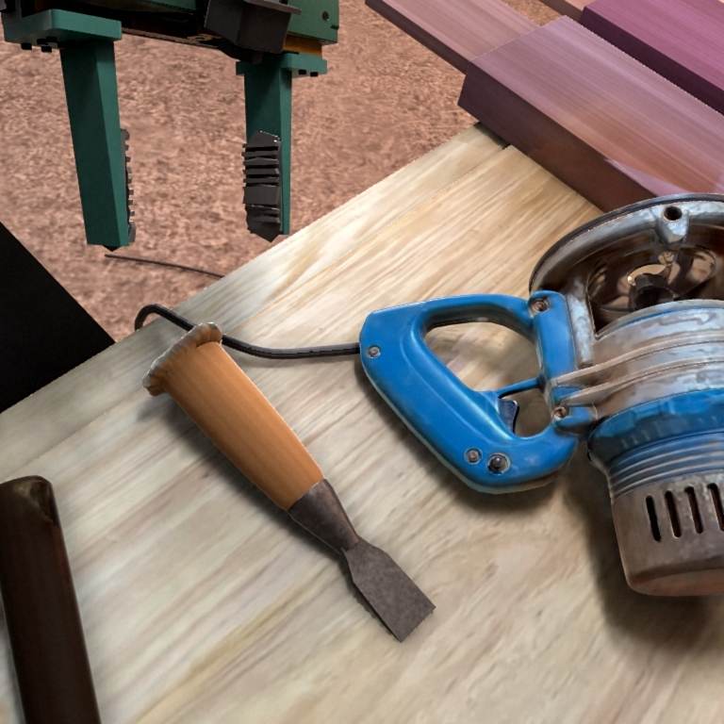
### Which has the lower depth value, the spot at column 660, row 139 or the wooden handled chisel at column 205, row 365? Answer in a sentence.
Looking at the spot at column 660, row 139 and the wooden handled chisel at column 205, row 365, what sits nearer the lens is the wooden handled chisel at column 205, row 365.

### The spot at column 26, row 364 and the spot at column 242, row 402: which one is nearer to the camera? Answer in a sentence.
Between the spot at column 242, row 402 and the spot at column 26, row 364, the nearer to the camera turns out to be the spot at column 242, row 402.

### Please give distance of the wooden handled chisel at column 205, row 365 from the spot at column 428, row 12. Answer in a sentence.
The direct distance between the wooden handled chisel at column 205, row 365 and the spot at column 428, row 12 works out to 0.440 metres.

